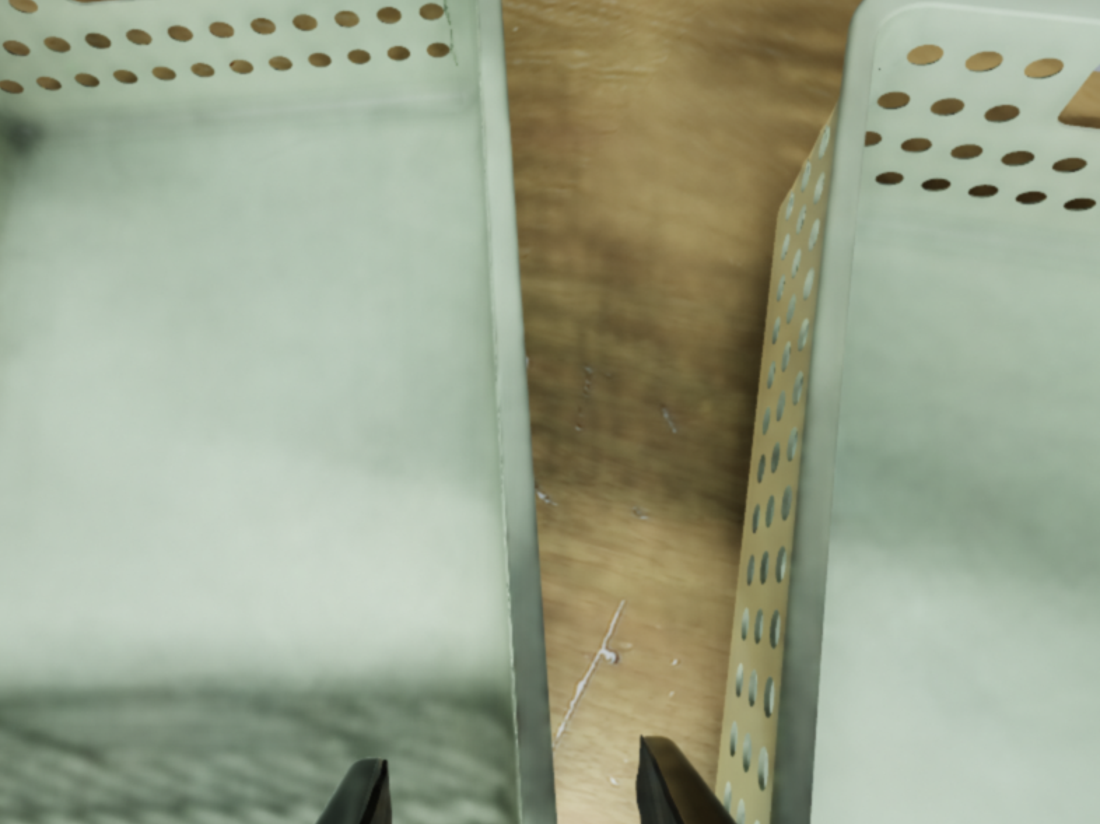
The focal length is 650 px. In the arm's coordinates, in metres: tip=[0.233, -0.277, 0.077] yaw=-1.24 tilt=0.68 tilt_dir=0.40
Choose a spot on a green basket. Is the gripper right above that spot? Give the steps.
Green basket: pixel (108, 599)
Where the gripper would land: (520, 738)
Gap right in the image ≈ -0.134 m
Gap up in the image ≈ 0.030 m
Image right, in the arm's axes = (cos(yaw), sin(yaw)) = (cos(-1.24), sin(-1.24)) = (0.325, -0.946)
Image up, in the arm's axes = (-sin(yaw), cos(yaw)) = (0.946, 0.325)
Move = gap right * image right + gap up * image up = -0.134 * (0.325, -0.946) + 0.030 * (0.946, 0.325) = (-0.015, 0.137) m
Goal = tip + move = (0.233, -0.277) + (-0.015, 0.137) = (0.218, -0.140) m
Length of the move = sqrt((-0.015)^2 + 0.137^2) = 0.138 m
Lined up (within 0.02 m)? 0.138 >= 0.02, so no
